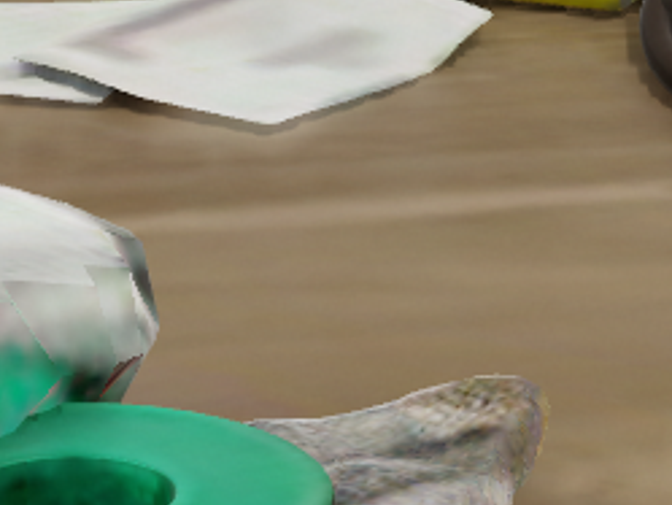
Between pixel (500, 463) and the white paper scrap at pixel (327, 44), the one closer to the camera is pixel (500, 463).
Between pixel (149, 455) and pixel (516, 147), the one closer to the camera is pixel (149, 455).
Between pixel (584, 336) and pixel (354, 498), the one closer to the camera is pixel (354, 498).
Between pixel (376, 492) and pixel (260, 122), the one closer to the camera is pixel (376, 492).
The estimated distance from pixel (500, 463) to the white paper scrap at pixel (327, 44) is 0.194 m.
